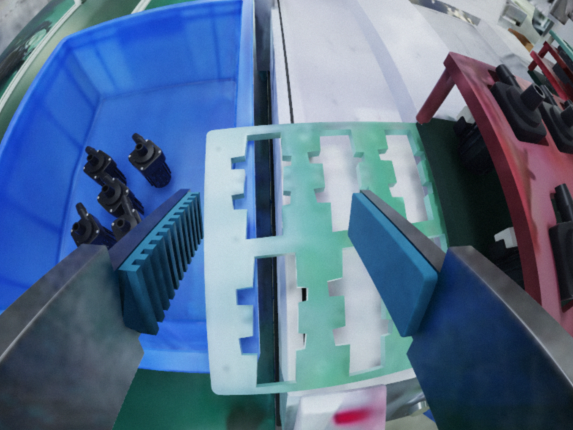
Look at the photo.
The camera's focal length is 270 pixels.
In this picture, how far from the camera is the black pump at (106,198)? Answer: 27.3 cm
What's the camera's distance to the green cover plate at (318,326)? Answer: 15.5 cm
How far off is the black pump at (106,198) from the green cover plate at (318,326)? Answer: 28.0 cm
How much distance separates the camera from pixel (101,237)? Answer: 26.8 cm
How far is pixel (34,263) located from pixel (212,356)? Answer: 32.1 cm
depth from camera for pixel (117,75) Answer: 38.3 cm
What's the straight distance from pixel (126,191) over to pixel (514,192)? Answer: 35.6 cm
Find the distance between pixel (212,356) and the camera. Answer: 14.5 cm
